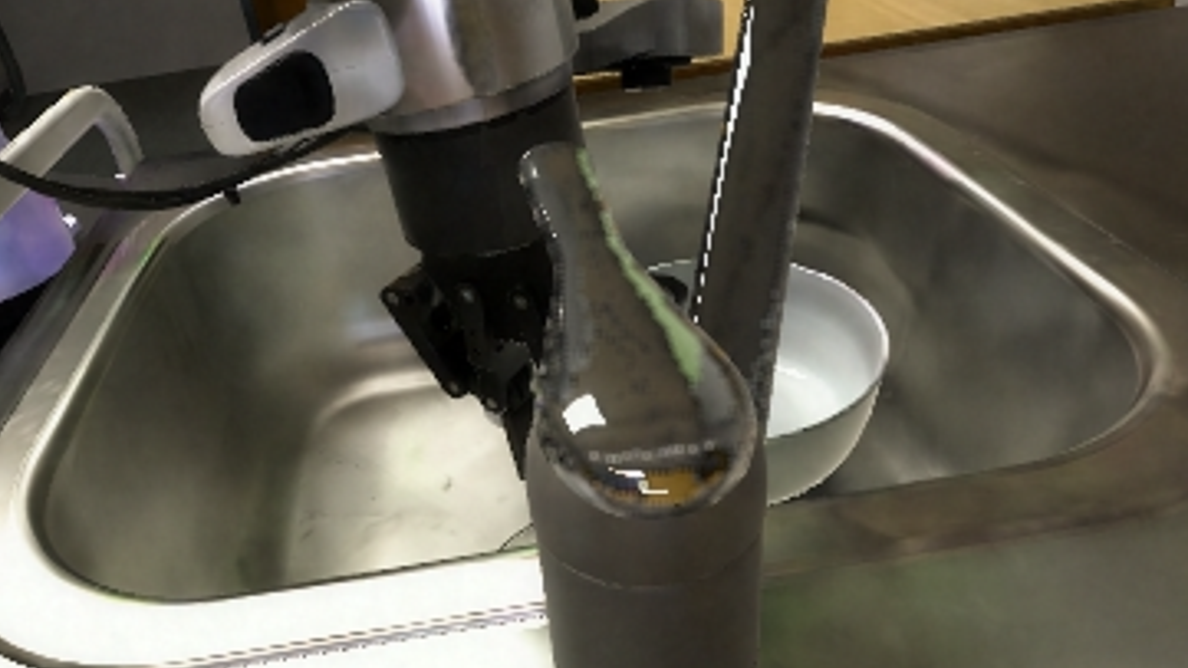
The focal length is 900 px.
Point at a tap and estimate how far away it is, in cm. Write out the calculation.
Location: (686, 630)
Edge pixels: (547, 613), (759, 613)
Apparent size = 759 - 547 = 212 px
Physical size: about 4.0 cm
Depth = focal length * physical size / apparent size = 900 * 4.0 / 212 = 17.0 cm
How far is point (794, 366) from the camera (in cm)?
55.5
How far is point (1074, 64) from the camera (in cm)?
55.9
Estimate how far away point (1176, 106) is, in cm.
48.6
